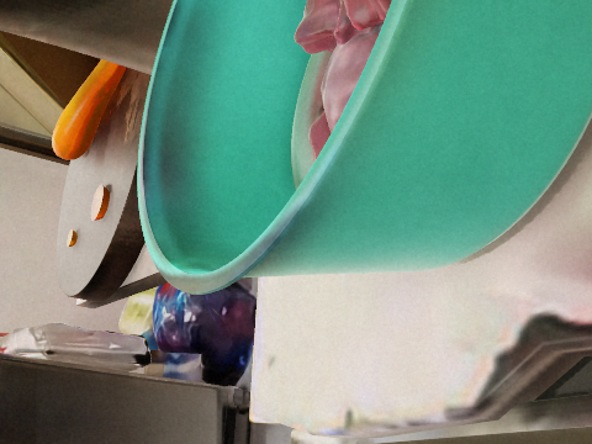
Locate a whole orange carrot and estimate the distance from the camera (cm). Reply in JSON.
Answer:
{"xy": [85, 122], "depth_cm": 101.8}

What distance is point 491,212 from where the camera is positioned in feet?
0.882

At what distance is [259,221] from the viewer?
0.364 metres

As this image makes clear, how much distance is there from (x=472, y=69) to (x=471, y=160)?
3.2cm

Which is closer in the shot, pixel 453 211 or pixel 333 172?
pixel 333 172

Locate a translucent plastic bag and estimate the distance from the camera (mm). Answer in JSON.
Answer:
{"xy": [68, 345], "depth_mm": 1809}

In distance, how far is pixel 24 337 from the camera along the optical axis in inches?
70.80

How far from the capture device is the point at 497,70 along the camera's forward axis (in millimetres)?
233

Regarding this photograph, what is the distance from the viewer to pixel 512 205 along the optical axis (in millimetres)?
270

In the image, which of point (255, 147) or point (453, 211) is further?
point (255, 147)

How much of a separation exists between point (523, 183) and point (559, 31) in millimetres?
51

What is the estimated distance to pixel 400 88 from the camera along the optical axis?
0.217 metres

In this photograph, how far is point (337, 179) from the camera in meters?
0.228

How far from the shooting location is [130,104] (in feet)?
3.050

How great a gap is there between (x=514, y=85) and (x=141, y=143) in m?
0.207

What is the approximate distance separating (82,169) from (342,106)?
2.687 feet

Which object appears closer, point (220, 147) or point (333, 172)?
point (333, 172)

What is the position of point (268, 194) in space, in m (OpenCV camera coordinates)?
(-0.014, -0.014, 0.381)

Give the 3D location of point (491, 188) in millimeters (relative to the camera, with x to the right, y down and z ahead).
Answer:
(65, -11, 259)
